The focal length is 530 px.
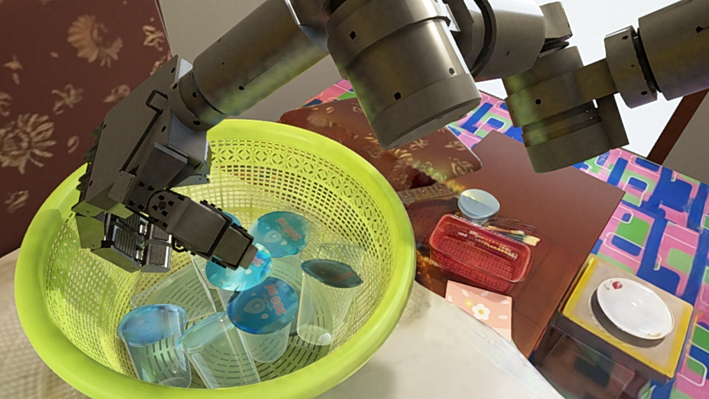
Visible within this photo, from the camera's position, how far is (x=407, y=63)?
0.28 meters

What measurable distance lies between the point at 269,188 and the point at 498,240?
0.80 m

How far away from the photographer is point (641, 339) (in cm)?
133.0

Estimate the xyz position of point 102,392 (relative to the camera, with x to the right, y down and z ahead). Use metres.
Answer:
(-0.181, 0.138, 0.376)

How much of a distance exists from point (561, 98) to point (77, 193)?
47.4 cm

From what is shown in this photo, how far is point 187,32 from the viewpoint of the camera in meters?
1.67

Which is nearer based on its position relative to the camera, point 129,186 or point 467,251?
point 129,186

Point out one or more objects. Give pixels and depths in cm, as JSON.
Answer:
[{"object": "white plate", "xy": [634, 314], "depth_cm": 138.3}, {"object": "green plastic basket", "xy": [305, 386], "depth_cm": 39.0}, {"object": "cup", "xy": [319, 320], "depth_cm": 55.9}, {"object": "red plastic basket", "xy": [504, 276], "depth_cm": 127.5}]

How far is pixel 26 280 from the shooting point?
43.4 centimetres

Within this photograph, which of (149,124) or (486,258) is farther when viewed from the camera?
(486,258)

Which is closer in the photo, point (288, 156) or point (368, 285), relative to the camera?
point (368, 285)

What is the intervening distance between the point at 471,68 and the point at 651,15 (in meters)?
0.18

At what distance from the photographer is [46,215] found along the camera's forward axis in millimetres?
490

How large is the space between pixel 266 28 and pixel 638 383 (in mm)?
1406

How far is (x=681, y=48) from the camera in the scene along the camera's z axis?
1.344 ft

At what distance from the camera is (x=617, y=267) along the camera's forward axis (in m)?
1.51

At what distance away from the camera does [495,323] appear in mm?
1163

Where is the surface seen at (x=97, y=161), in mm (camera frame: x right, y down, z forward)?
(-207, -30, 424)
